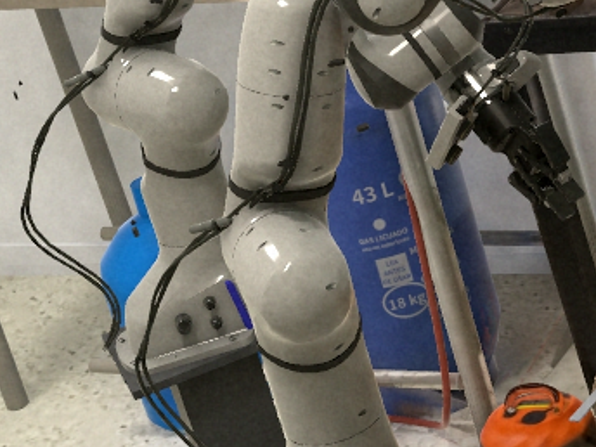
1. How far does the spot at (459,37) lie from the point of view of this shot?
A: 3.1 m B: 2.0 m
A: 3.1 m
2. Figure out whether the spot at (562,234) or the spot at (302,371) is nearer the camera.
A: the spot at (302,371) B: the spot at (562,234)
A: the spot at (302,371)
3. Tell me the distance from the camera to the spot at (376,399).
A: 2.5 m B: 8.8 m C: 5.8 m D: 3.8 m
A: 2.5 m
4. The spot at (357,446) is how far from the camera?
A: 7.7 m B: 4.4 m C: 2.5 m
C: 2.5 m
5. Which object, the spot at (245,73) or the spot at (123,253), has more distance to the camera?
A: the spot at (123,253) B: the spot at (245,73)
A: the spot at (123,253)
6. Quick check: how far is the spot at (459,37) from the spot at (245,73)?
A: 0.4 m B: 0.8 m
B: 0.8 m
